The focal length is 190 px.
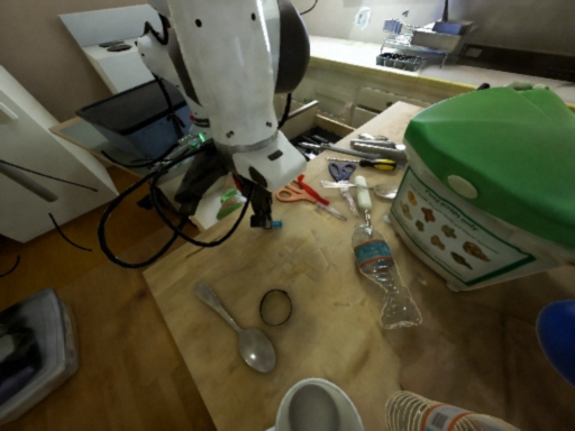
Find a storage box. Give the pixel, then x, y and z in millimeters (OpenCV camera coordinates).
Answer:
(51, 313), at (-1313, 546, 1038)

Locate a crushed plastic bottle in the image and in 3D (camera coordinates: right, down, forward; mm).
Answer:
(375, 247), at (152, 55, 322)

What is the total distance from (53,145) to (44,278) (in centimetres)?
94.8

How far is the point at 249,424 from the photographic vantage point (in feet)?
0.800

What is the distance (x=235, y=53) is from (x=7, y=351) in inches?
63.98

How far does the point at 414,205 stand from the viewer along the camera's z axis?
325mm

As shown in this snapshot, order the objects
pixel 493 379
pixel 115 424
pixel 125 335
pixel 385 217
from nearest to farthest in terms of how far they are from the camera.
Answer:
pixel 493 379, pixel 385 217, pixel 115 424, pixel 125 335

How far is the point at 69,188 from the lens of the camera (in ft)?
4.795

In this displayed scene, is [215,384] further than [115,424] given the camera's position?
No

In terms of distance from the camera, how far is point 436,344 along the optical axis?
284 mm

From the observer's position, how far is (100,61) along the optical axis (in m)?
1.273

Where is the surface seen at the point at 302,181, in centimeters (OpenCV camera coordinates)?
(4.2, -9.6, 52.1)

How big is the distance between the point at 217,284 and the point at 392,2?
196.6 cm

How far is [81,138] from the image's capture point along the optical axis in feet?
3.367

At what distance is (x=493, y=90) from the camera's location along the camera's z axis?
28.3cm

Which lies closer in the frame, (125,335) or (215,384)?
(215,384)

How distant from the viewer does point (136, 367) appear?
1.005 metres

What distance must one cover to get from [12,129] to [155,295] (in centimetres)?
176.7

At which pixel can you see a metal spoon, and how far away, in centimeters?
(255, 339), 29.8 centimeters

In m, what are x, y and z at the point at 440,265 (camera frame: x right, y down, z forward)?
(0.269, 0.088, 0.328)

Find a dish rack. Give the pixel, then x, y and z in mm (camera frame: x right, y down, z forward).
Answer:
[434,37], at (765, -929, 975)

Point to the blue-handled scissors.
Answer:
(344, 173)
